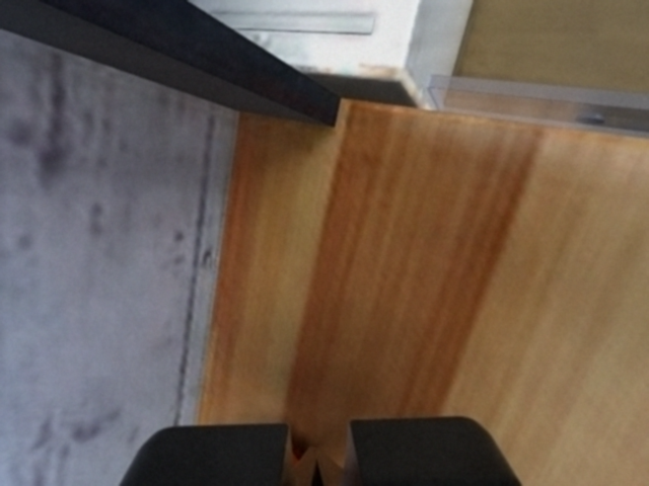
How far left/right must the TCP travel to sit in line with the spot at 167,272 in centimeters? 6.0 centimeters left
How far left/right must the TCP travel to sit in line with the spot at 383,29 in centimeters? 3.1 centimeters right
How far left/right must the TCP travel to sit in line with the spot at 235,182 in centimeters? 3.5 centimeters left
Report the distance the spot at 167,272 lies ahead of the fingertips along the gripper's heading. In centimeters, please. 1.9 centimeters
how much further does the gripper need to advance to be level with the spot at 235,182
In centimeters, please. 4.4 centimeters
Up or down relative to the camera picture to get the arm pointing at the spot at 383,29? up
In the robot's wrist image, does the tool tip move up or down to aim at the spot at 167,272? up
